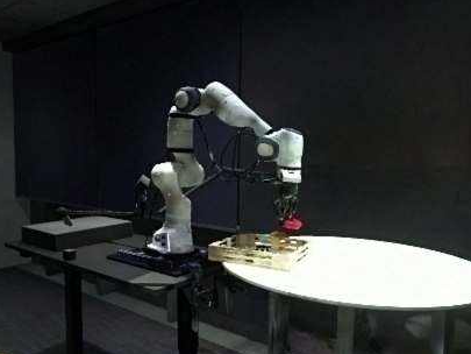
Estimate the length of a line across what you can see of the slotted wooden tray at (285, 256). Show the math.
True size ≈ 36.7 cm
Opposite edges: (208, 245), (308, 257)
Size in the image = √((308 - 208)² + (257 - 245)²) = 101 px
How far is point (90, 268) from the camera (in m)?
1.70
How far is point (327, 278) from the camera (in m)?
1.22
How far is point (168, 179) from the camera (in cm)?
167.8
